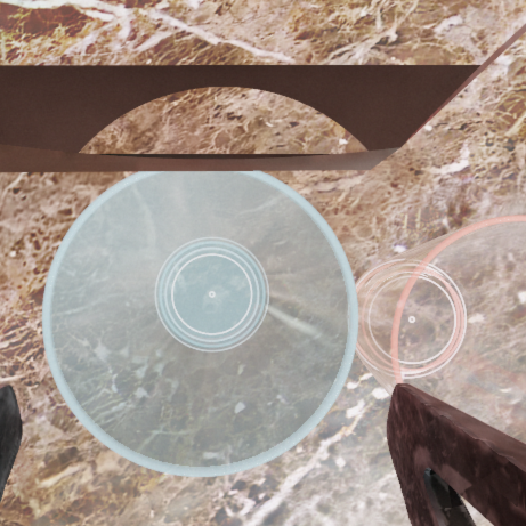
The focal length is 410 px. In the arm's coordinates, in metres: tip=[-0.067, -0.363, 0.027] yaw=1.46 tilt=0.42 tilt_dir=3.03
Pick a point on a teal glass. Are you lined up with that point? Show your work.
Teal glass: pixel (154, 270)
Going straight down, the gripper lands at: (214, 335)
Error right in the image ~ -0.028 m
Error up in the image ~ 0.033 m
Image right, in the arm's axes = (cos(yaw), sin(yaw)) = (cos(1.46), sin(1.46)) = (0.111, 0.994)
Image up, in the arm's axes = (-sin(yaw), cos(yaw)) = (-0.994, 0.111)
Move = error right * image right + error up * image up = -0.028 * (0.111, 0.994) + 0.033 * (-0.994, 0.111) = (-0.036, -0.024) m
Goal = tip + move = (-0.067, -0.363) + (-0.036, -0.024) = (-0.103, -0.387) m
Distance to move = sqrt((-0.036)**2 + (-0.024)**2) = 0.043 m
Lined up (within 0.02 m)? 0.043 >= 0.02, so no
